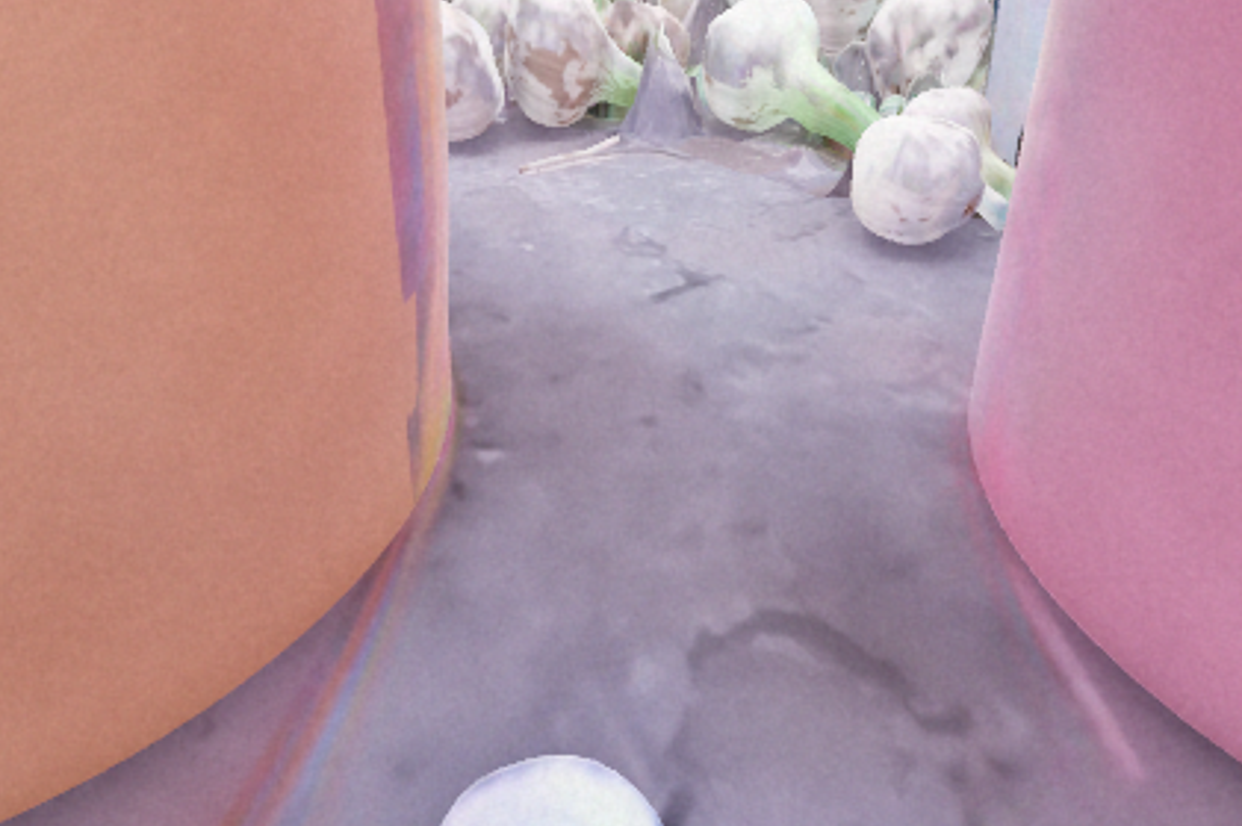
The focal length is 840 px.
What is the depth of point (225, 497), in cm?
13.8
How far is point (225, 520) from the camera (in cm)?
14.0
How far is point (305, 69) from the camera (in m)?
0.120
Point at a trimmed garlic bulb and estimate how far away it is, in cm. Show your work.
Position in the image: (924, 190)
Edges: (918, 118), (918, 244)
Size in pixels = 244 - 118 = 126 px
Physical size ≈ 4.4 cm
Depth = focal length * physical size / size in pixels = 840 * 4.4 / 126 = 29.3 cm
